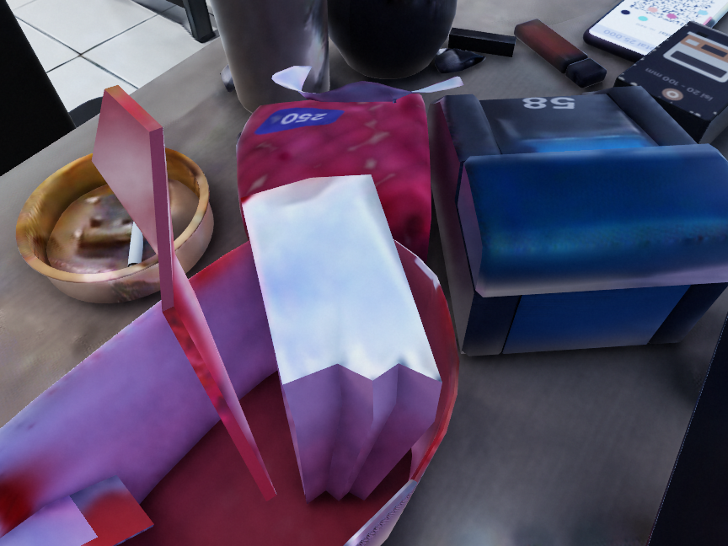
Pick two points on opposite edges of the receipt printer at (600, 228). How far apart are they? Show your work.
True size ≈ 12.9 cm
Edges: (591, 91), (608, 347)
Size in the image = sqrt((608 - 591)^2 + (347 - 91)^2) = 257 px
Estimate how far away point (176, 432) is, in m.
0.219
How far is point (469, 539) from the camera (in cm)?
21.5
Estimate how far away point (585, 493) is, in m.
0.225
